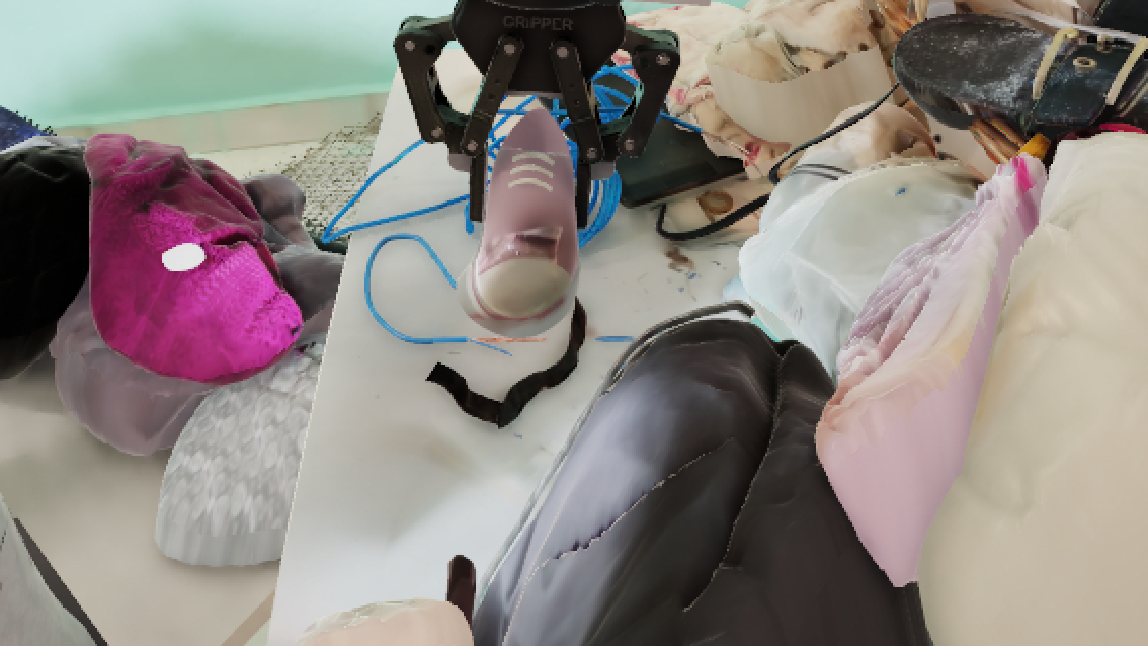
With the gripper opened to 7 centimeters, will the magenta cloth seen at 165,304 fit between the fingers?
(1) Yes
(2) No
(2) No
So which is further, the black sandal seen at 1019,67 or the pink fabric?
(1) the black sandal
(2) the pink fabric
(1) the black sandal
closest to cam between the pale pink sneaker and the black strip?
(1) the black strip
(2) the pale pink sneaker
(2) the pale pink sneaker
